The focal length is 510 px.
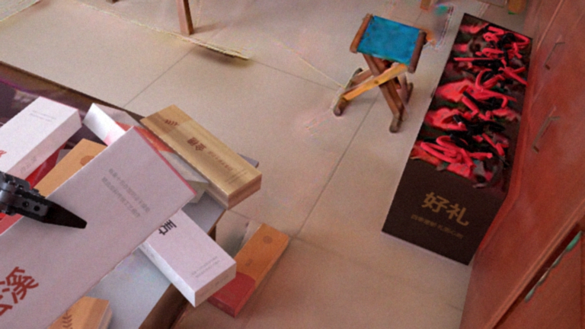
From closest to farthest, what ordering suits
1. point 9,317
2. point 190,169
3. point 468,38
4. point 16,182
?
point 9,317
point 16,182
point 190,169
point 468,38

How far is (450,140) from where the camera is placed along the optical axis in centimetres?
141.7

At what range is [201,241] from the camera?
876 mm

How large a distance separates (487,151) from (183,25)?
144.4 centimetres

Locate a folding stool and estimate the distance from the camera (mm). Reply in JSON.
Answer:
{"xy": [398, 43], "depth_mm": 1902}

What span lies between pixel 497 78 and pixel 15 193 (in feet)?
5.09

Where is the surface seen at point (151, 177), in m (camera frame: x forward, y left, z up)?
(0.488, 0.135, -0.012)

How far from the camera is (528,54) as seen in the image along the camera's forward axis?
1850 millimetres

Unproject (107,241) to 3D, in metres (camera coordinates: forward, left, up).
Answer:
(0.472, 0.172, -0.071)

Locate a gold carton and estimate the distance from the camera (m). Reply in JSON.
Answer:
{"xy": [222, 170], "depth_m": 1.000}

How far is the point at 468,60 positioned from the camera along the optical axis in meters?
1.76

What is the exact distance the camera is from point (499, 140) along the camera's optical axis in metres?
1.46

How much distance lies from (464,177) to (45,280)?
1.11 metres

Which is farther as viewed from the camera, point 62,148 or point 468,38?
point 468,38

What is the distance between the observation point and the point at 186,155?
3.340ft

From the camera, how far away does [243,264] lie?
1394 millimetres

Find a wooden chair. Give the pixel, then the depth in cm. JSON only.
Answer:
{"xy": [187, 22], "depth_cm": 223.5}

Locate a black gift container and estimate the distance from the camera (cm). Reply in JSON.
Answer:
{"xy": [438, 191], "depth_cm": 141.8}

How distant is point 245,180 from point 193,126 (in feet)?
0.62

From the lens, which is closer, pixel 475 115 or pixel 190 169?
pixel 190 169

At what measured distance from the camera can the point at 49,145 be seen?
96.1 cm

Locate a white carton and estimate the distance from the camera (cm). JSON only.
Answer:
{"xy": [30, 253], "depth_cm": 45.5}
